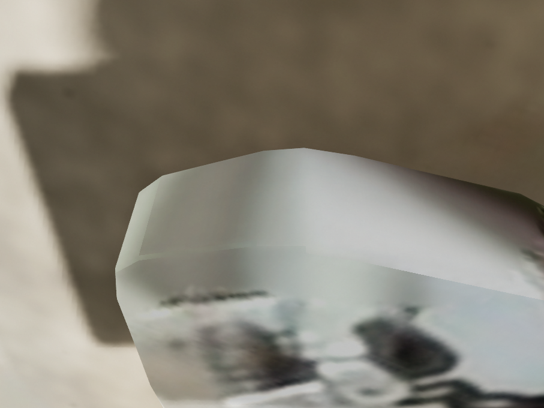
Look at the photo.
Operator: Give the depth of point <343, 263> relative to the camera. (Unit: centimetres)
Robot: 10.3 cm.
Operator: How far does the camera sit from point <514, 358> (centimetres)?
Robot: Roughly 11.6 cm.
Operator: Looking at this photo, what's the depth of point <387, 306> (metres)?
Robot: Point <387, 306> sits about 0.109 m away.
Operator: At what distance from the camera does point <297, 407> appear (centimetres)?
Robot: Roughly 13.5 cm.
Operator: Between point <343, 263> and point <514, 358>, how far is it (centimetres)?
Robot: I'd say 3.7 cm.
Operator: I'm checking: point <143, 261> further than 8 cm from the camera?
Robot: Yep
